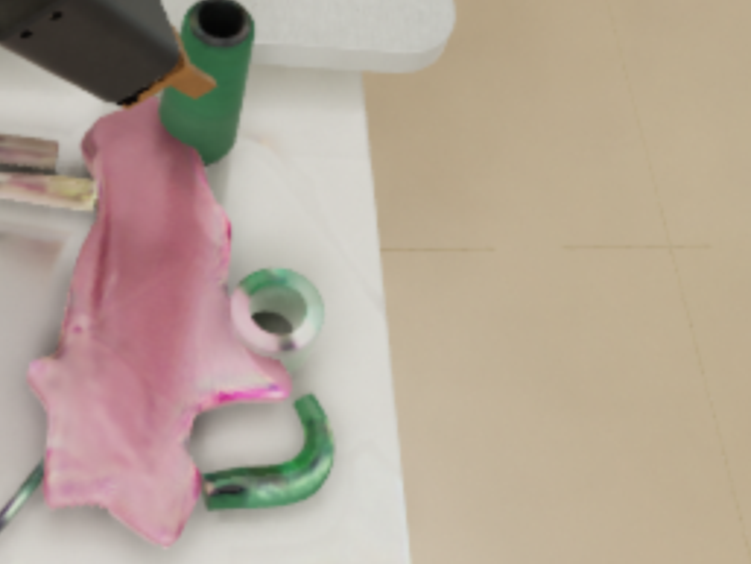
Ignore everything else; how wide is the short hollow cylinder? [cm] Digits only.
4.9

